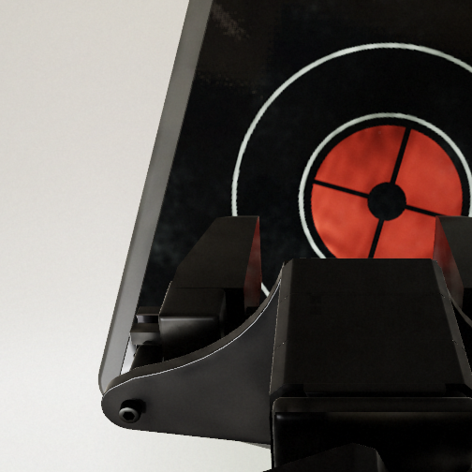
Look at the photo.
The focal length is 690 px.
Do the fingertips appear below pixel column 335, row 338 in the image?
No.
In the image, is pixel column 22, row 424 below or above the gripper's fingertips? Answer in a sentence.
Pixel column 22, row 424 appears below the gripper's fingertips in the image.
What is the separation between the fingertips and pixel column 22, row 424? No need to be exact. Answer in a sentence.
Pixel column 22, row 424 lies roughly 0.15 meters from the fingertips.
